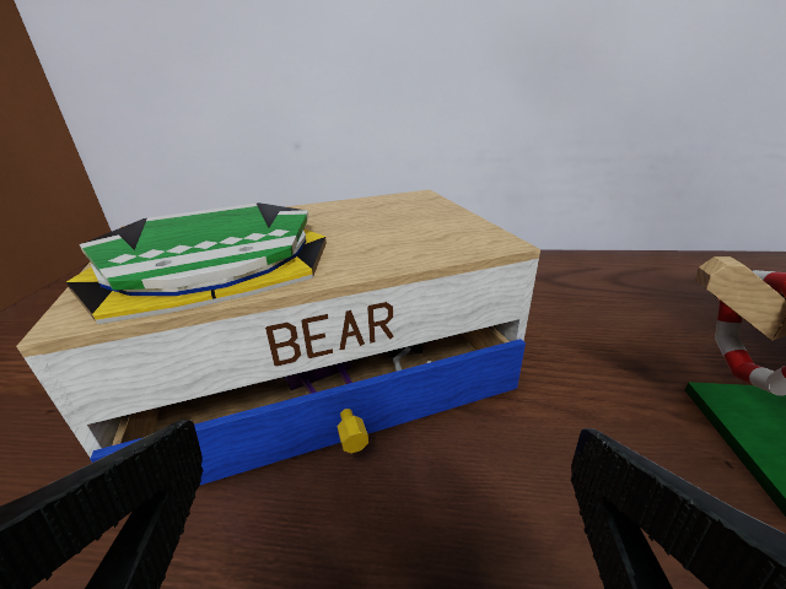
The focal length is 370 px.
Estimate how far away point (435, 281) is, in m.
0.255
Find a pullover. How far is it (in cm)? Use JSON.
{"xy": [143, 264], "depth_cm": 22.4}
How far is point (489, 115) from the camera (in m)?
0.523
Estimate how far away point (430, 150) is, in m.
0.552
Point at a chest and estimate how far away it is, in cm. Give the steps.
Pixel: (354, 292)
Endpoints: (67, 423), (538, 248)
Span in the image = √((538 - 67)² + (423 - 248)²) = 502 px
True span ≈ 31.9 cm
Depth = focal length · true span / span in the image = 370 · 31.9 / 502 = 23.5 cm
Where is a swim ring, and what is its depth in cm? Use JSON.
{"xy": [725, 320], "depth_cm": 26.0}
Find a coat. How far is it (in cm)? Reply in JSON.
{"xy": [108, 307], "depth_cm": 20.4}
